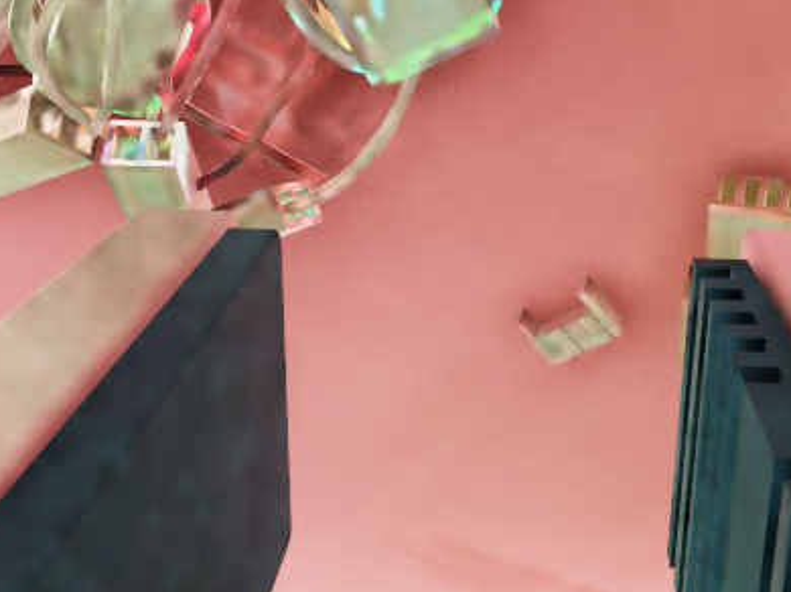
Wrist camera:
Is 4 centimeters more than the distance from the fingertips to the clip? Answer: No
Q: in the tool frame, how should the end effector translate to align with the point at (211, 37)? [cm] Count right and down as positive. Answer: -2.7, -1.6
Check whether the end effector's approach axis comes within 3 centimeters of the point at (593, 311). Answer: Yes
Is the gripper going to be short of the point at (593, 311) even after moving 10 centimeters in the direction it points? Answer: No
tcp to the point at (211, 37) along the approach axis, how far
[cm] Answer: 4.8
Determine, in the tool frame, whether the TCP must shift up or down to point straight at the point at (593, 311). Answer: down
